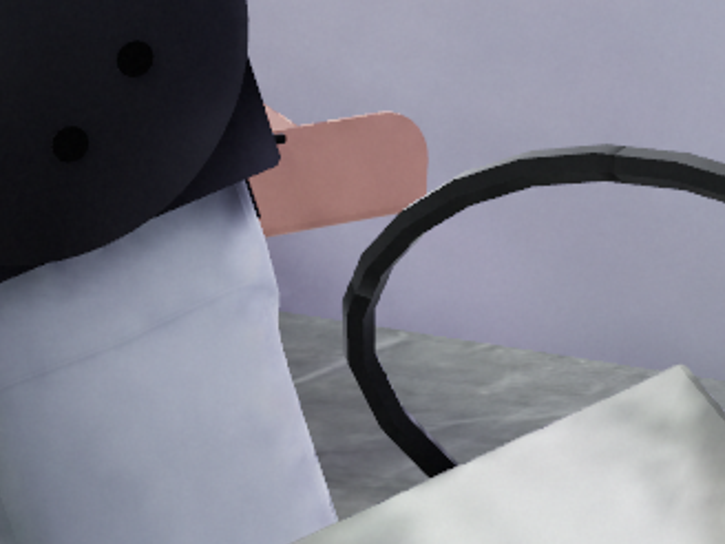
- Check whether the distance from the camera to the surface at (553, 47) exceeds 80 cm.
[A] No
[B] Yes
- B
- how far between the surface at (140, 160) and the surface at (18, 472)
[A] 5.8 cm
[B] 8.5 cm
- A
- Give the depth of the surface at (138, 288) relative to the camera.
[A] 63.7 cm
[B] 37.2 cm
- A
